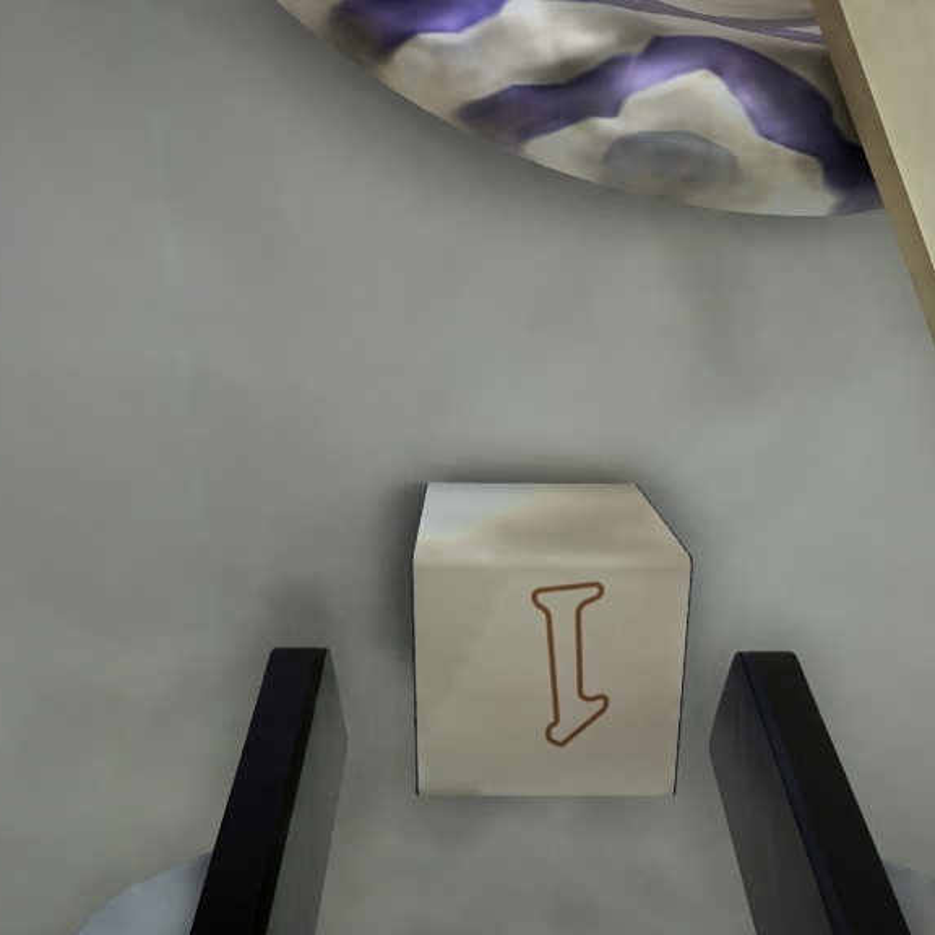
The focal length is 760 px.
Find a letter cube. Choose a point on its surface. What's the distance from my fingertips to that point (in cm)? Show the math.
Where the fingertips would meet: at (531, 676), depth: about 9.9 cm
Letter cube: at (562, 650), depth: about 8.3 cm
Ahead = object depth - fingertip depth = 8.3 - 9.9 = -1.6 cm
Right of the fingertips: about 0.3 cm
Down from the fingertips: about -0.7 cm
Distance = sqrt(ahead^2 + right^2 + down^2) = sqrt((-1.6)^2 + 0.3^2 + (-0.7)^2) = 1.8 cm
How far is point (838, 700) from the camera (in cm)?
12.0
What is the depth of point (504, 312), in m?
0.10
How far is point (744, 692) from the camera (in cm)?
8.8
